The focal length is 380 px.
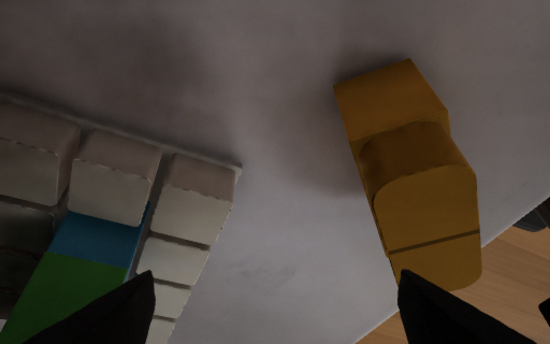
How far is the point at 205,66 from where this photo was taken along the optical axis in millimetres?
138

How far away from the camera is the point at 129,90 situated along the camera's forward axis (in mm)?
144

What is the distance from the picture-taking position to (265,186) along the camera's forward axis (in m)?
0.18

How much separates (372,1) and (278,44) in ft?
0.11

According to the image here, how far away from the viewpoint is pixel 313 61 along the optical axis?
13.8 centimetres

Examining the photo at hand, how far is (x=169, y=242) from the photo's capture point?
6.43 inches

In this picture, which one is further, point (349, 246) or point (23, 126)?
point (349, 246)

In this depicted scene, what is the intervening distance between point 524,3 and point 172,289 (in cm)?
18.4

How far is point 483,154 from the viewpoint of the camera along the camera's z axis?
16.7 centimetres

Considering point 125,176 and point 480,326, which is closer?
point 480,326

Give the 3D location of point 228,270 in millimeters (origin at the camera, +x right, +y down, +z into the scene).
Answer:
(-26, 56, 216)

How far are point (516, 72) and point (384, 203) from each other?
3.35 inches

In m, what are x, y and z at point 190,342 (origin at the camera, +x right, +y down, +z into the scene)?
(-0.059, 0.119, 0.267)

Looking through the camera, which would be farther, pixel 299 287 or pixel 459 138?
pixel 299 287

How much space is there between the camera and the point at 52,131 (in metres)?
0.14

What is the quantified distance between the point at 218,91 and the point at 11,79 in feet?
0.25

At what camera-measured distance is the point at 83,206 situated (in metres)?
0.15
